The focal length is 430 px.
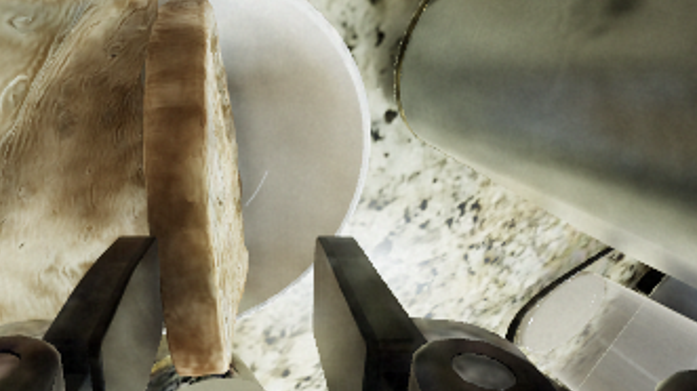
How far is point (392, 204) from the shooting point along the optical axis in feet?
0.783

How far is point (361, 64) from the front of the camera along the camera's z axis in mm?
192

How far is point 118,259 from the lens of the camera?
0.195ft

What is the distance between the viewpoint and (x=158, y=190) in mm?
77

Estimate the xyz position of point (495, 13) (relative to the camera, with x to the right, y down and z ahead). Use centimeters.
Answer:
(4.1, -5.6, 15.3)

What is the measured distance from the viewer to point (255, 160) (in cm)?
17.0

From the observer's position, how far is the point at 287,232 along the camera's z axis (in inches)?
6.25

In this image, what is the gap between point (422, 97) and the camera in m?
0.178

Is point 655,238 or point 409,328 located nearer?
point 409,328

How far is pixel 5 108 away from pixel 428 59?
146mm

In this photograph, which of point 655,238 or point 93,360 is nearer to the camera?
point 93,360

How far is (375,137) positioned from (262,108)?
67mm

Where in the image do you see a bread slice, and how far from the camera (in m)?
(213,291), 0.080 m

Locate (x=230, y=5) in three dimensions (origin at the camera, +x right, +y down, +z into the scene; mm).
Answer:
(-37, -57, 127)

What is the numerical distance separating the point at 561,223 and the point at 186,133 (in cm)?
29.6

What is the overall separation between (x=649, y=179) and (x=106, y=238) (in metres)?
0.134

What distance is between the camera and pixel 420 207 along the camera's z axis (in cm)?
25.0
